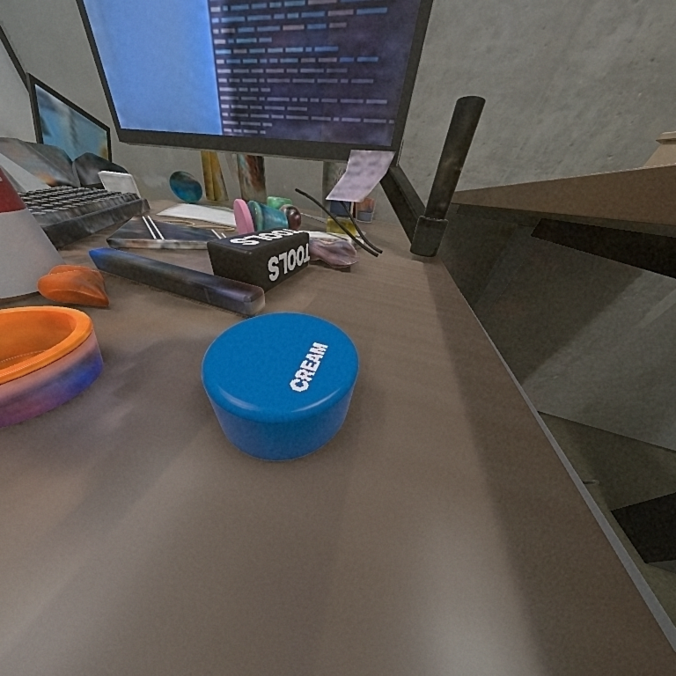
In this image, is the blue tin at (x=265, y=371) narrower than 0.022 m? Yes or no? no
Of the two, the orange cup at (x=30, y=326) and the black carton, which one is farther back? the black carton
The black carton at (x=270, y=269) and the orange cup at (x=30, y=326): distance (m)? 0.130 m
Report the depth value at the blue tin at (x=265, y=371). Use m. 0.069 m
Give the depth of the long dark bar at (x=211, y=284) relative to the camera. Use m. 0.146 m
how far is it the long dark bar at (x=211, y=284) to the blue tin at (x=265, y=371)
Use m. 0.115 m
